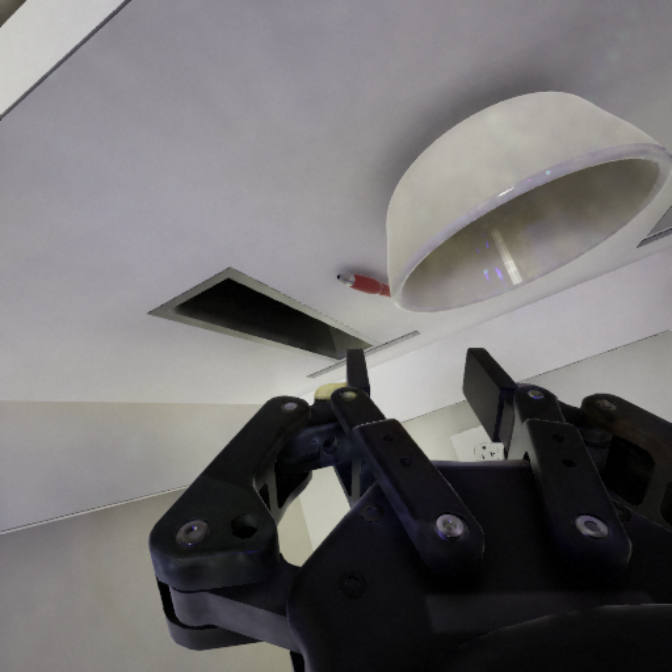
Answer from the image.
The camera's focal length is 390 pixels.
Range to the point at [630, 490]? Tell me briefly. About 11.5cm from the camera.
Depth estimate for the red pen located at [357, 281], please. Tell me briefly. About 29.5cm.
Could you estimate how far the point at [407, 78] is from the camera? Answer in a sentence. It's roughly 15.5cm from the lens.
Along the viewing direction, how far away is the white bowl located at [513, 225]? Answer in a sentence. Its depth is about 24.5cm.
